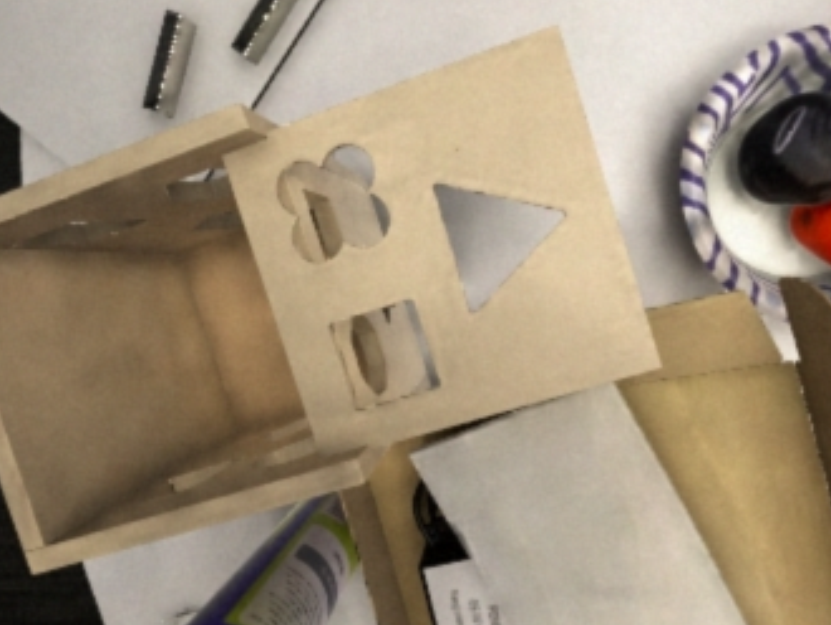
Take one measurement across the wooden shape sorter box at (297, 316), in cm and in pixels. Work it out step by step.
Physical size ≈ 14.0 cm
Edges: (228, 106), (354, 485)
Size in pixels = √((354 - 228)² + (485 - 106)²) = 399 px
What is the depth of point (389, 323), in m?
0.27
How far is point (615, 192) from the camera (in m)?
0.30
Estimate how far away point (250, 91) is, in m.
0.31
